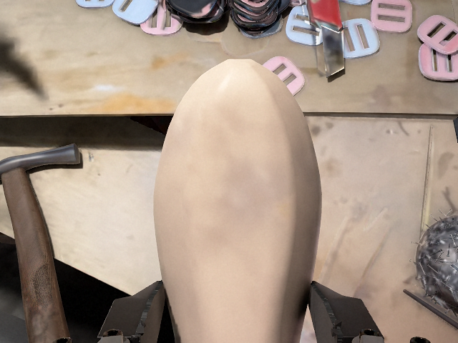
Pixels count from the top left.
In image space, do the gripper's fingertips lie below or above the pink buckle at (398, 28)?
Below.
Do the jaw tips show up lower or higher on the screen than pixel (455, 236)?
Lower.
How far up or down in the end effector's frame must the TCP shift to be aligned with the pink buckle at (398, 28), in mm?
135 millimetres up.
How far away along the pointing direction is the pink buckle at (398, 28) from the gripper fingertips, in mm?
321 millimetres.
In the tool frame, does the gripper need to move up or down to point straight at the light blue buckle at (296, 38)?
Up.
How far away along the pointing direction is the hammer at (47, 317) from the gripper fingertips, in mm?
246 millimetres.
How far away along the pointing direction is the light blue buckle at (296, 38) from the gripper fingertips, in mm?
317 millimetres.
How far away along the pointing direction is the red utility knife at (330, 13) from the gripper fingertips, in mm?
313 millimetres.
